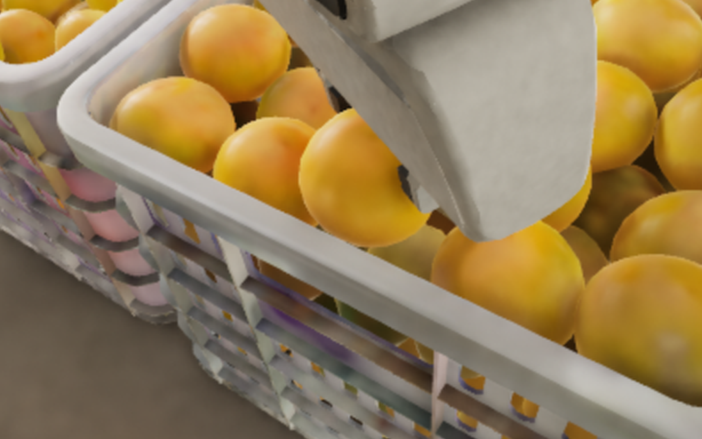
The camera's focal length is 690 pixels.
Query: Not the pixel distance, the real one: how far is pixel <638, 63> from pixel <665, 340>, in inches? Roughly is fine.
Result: 7 inches
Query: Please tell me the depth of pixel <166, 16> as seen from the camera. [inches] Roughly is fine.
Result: 15 inches
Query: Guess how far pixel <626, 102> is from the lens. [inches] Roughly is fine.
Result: 14 inches
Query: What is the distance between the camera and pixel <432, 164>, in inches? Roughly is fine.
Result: 8 inches
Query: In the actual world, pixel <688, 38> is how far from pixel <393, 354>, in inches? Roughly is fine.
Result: 9 inches
